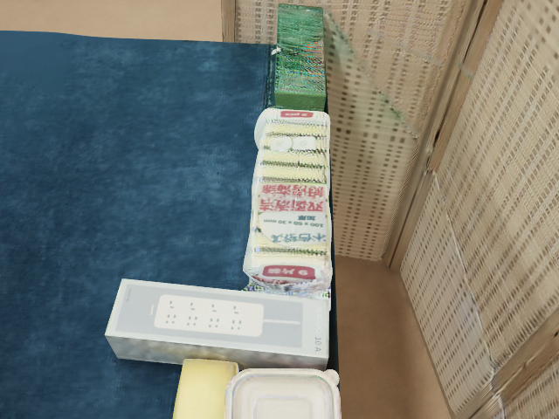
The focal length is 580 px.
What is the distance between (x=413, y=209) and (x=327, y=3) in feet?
2.001

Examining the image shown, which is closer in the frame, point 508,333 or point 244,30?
point 508,333

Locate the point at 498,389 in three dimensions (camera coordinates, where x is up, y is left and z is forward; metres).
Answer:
(-0.360, -0.436, 1.163)

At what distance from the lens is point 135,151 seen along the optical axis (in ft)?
3.097

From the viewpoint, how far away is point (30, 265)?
31.74 inches

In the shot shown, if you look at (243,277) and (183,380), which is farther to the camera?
(243,277)

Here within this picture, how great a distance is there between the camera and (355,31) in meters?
1.081

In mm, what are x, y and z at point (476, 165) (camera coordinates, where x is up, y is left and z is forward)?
(85, -381, 1127)

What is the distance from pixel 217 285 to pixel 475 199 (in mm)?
600

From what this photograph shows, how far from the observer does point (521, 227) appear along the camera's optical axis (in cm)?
100.7

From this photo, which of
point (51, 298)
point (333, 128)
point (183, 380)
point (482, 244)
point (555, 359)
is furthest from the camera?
point (333, 128)

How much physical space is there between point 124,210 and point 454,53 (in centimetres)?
68.5

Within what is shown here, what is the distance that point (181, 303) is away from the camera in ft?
2.315

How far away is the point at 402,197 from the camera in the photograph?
1478mm

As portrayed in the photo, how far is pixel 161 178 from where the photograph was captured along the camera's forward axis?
91.1 centimetres

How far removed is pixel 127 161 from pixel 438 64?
23.63 inches

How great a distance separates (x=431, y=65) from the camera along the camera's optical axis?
110.1 centimetres

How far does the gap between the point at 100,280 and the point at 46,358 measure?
122 millimetres

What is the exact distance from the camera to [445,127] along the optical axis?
1.236m

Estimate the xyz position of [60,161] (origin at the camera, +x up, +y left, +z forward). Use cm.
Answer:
(7.5, 34.7, 92.4)

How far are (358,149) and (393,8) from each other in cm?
36.8

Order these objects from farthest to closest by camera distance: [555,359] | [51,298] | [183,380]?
[555,359] → [51,298] → [183,380]

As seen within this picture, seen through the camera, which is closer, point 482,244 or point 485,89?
point 485,89
